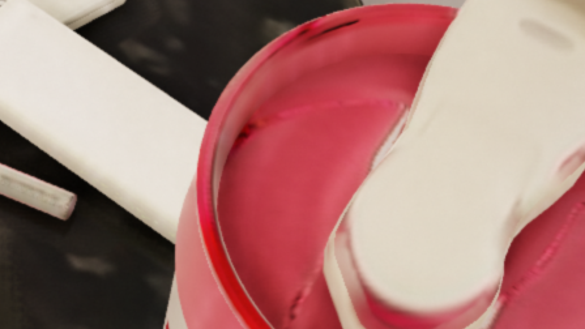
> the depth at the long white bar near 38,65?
Approximately 46cm
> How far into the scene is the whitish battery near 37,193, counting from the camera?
Approximately 45cm
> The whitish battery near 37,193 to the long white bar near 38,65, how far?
Approximately 5cm
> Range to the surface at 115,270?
Approximately 45cm
